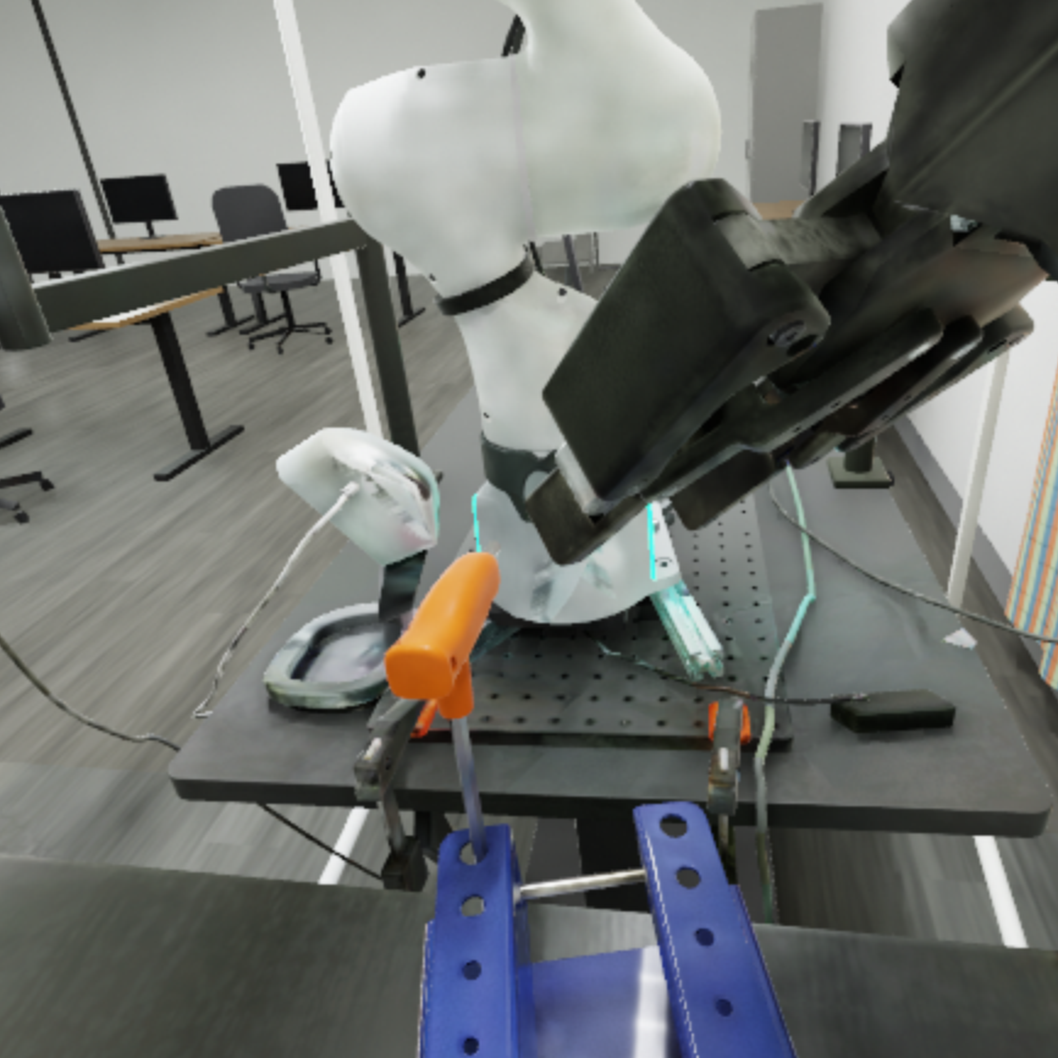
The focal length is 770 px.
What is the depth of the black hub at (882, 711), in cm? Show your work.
Real size ≈ 8.0 cm
Opposite edges: (831, 714), (954, 707)
Apparent size = √((954 - 831)² + (714 - 707)²) = 123 px
Depth = focal length × real size / apparent size = 770 × 8.0 / 123 = 50.1 cm
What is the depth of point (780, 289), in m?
0.112
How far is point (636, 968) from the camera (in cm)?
30.7
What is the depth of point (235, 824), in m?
1.666
